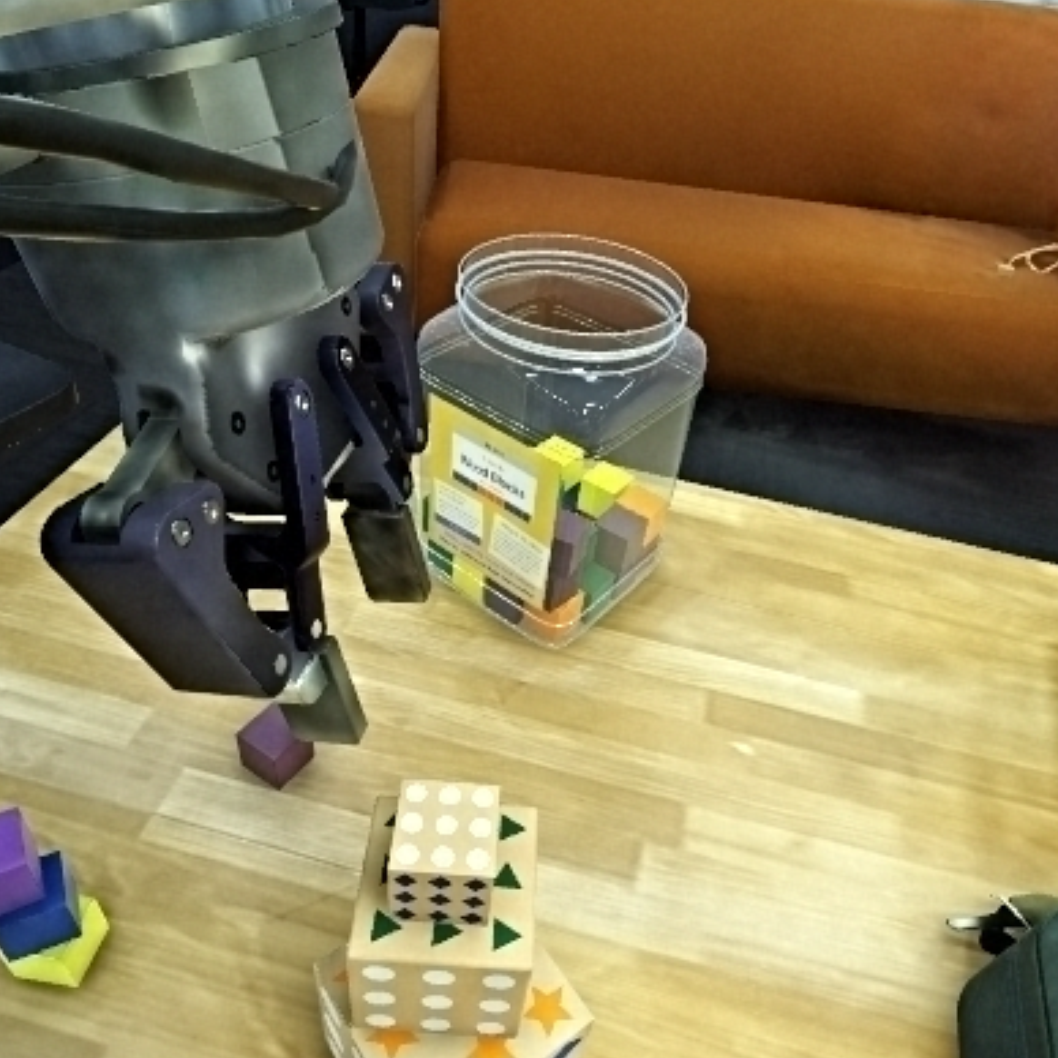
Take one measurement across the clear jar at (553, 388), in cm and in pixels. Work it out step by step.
Real size ≈ 22.2 cm
Edges: (498, 618), (590, 237)
Apparent size = sqrt((590 - 498)^2 + (618 - 237)^2) = 392 px
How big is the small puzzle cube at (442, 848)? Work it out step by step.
Real size ≈ 3.9 cm
Edges: (438, 921), (447, 782)
Apparent size = sqrt((447 - 438)^2 + (921 - 782)^2) = 139 px
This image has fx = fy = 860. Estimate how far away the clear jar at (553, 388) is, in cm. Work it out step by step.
Distance from the camera = focal length * real size / apparent size = 860 * 22.2 / 392 = 48.7 cm
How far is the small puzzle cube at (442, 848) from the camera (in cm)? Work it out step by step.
Distance from the camera = focal length * real size / apparent size = 860 * 3.9 / 139 = 24.1 cm
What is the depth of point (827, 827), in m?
0.43
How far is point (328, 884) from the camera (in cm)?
38.5
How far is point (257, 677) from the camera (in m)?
0.19
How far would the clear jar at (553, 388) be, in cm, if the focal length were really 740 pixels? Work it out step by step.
Distance from the camera = focal length * real size / apparent size = 740 * 22.2 / 392 = 41.9 cm
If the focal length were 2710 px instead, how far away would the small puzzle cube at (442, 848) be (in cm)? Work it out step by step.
Distance from the camera = focal length * real size / apparent size = 2710 * 3.9 / 139 = 76.0 cm
